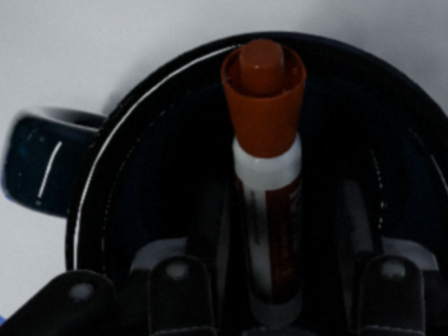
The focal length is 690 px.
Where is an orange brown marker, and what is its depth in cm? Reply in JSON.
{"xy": [277, 219], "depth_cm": 18.3}
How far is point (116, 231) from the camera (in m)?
0.174
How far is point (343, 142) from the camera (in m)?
0.244
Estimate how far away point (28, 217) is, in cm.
26.0
